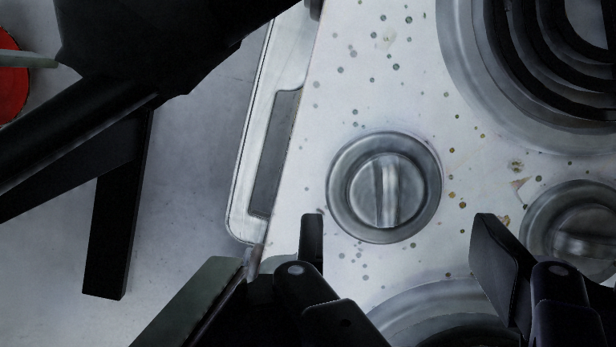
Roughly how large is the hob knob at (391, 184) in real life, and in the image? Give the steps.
Physical size ≈ 3.4 cm
Edge pixels: (357, 218), (413, 163)
Size in the image = √((413 - 357)² + (218 - 163)²) = 78 px
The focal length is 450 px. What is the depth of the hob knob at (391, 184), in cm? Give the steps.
Distance = focal length · physical size / size in the image = 450 · 3.4 / 78 = 19.6 cm
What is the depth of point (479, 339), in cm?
20.8
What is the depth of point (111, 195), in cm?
75.7
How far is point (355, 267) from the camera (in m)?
0.22
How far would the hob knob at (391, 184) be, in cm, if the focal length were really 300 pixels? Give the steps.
Distance = focal length · physical size / size in the image = 300 · 3.4 / 78 = 13.1 cm
